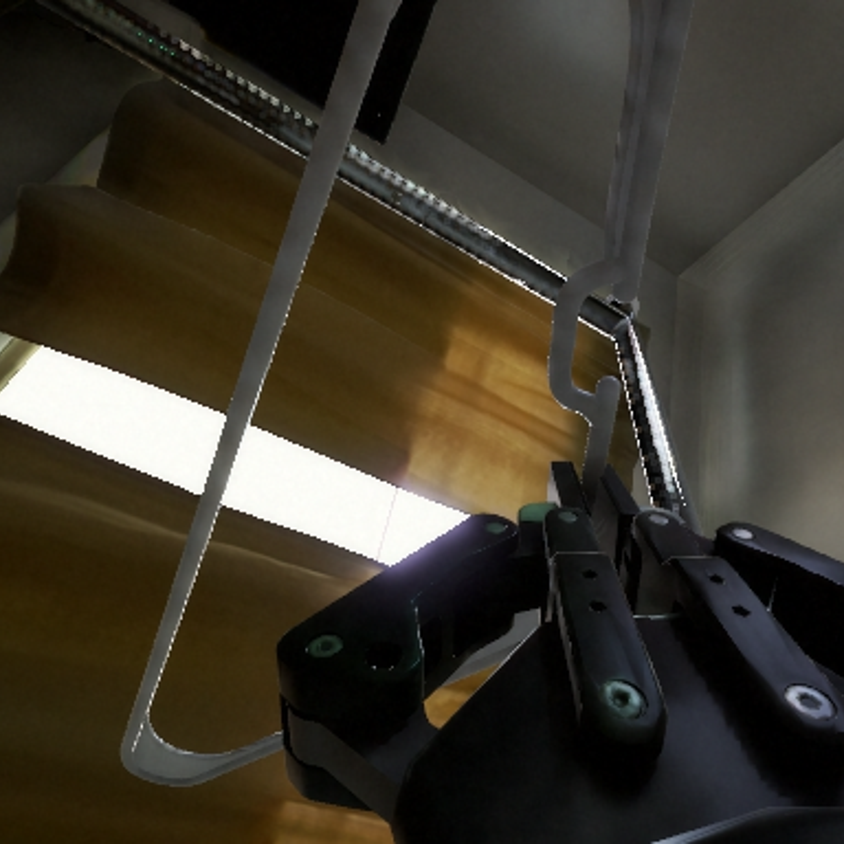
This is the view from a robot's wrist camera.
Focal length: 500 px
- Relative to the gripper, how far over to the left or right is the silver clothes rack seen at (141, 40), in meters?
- Should be 0.250 meters to the left.
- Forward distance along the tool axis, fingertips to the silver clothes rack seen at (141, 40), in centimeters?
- It's 22.3 centimeters.
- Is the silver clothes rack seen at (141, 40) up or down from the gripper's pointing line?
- You'd move up.
